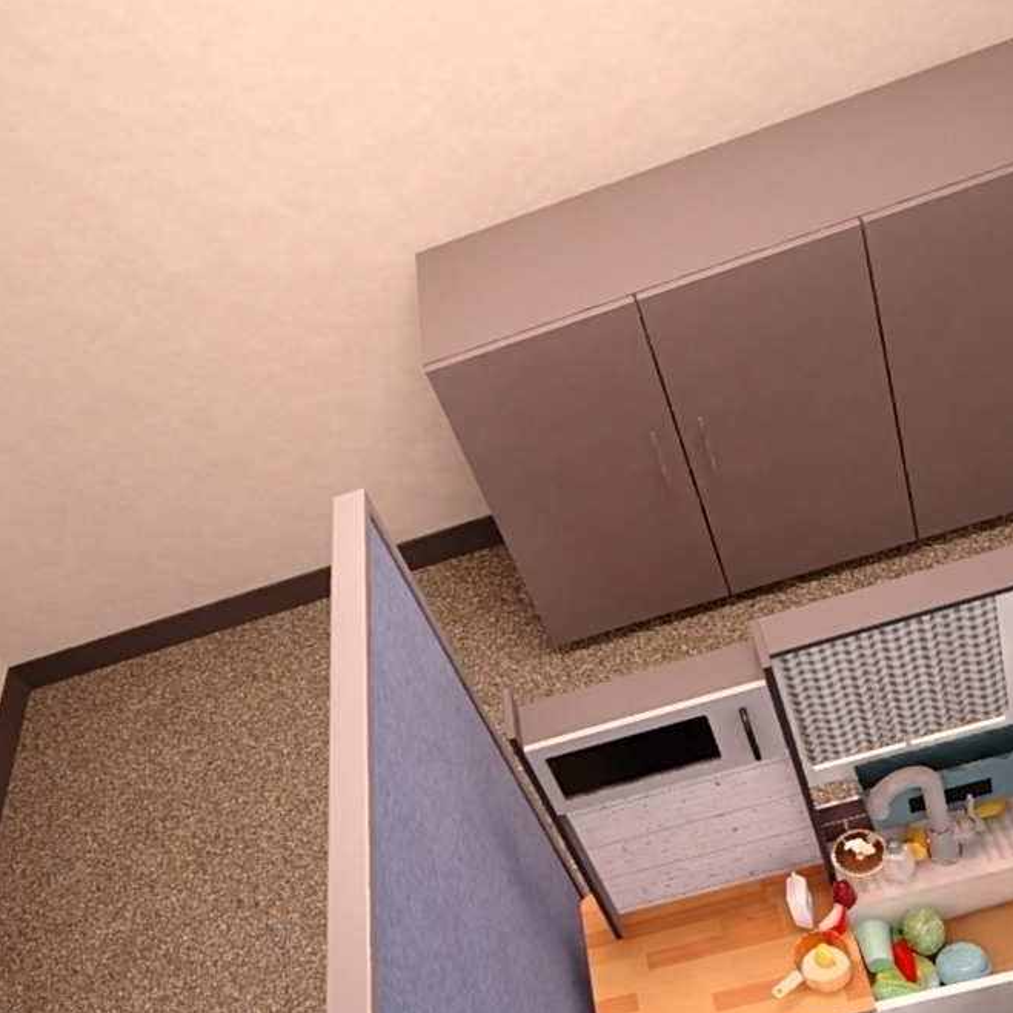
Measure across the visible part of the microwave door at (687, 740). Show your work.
Actual size ≈ 32.1 cm
Edges: (539, 782), (776, 716)
Size in the image = sqrt((776 - 539)^2 + (782 - 716)^2) = 246 px
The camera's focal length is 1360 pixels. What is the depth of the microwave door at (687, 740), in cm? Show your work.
Depth = focal length * actual size / size in the image = 1360 * 32.1 / 246 = 177.5 cm
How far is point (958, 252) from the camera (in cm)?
256.5
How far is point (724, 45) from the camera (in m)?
2.746
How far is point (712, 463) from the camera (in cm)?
284.7
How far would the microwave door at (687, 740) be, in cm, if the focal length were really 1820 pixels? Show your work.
Depth = focal length * actual size / size in the image = 1820 * 32.1 / 246 = 237.5 cm
